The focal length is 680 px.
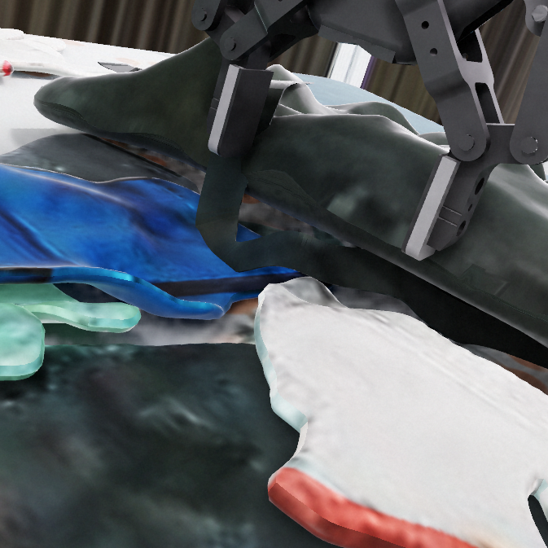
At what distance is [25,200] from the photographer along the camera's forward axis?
0.834 feet

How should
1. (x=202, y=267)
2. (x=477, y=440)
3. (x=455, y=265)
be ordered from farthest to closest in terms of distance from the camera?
(x=202, y=267)
(x=455, y=265)
(x=477, y=440)

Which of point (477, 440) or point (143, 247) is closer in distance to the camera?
point (477, 440)

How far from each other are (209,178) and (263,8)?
0.283 ft

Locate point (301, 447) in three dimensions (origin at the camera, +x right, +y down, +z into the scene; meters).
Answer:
(0.007, 0.042, 0.169)

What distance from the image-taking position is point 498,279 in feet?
0.779

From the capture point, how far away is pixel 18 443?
156 mm

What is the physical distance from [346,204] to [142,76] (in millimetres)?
123

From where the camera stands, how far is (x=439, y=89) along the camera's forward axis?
0.211 meters

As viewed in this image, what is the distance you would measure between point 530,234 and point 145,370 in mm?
139

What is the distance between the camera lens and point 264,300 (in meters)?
0.213

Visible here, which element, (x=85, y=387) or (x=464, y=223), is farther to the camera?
(x=464, y=223)

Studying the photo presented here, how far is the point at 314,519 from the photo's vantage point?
15.3 cm

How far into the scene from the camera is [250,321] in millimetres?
257

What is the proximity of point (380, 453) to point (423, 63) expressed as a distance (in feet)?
0.390

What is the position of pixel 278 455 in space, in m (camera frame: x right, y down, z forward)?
(0.001, 0.046, 0.178)

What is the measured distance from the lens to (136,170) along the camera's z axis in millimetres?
351
